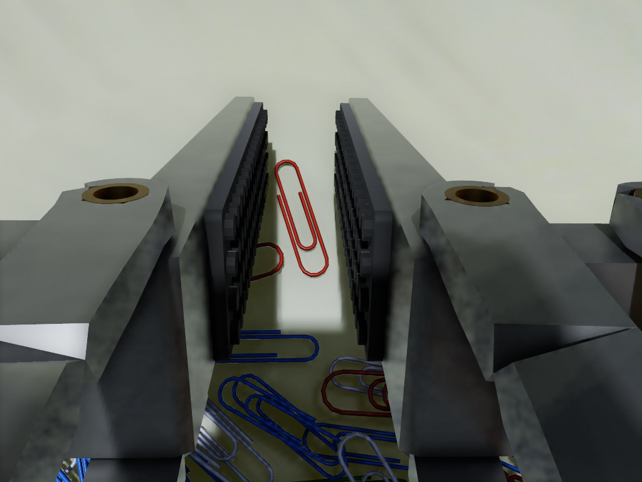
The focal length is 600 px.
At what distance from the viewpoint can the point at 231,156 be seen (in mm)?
89

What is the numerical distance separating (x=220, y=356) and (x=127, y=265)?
0.035m

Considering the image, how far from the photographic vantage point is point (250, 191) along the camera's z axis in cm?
9.4

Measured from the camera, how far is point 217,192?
2.88 inches

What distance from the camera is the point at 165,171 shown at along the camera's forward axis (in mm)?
79

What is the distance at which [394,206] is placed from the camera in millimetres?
67

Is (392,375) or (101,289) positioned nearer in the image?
(101,289)

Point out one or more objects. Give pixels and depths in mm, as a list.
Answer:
- red paper clip (301, 184): 152 mm
- blue paper clip (337, 426): 135 mm

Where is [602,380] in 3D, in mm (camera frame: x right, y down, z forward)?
(14, 7, 29)

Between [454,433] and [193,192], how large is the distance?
0.039 metres

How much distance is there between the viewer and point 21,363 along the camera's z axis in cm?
3.0

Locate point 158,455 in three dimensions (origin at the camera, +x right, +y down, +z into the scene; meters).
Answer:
(-0.017, 0.022, 0.061)

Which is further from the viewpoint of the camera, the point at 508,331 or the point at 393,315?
the point at 393,315

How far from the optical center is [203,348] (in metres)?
0.067

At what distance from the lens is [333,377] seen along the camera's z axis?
137mm

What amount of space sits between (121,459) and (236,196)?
0.110ft
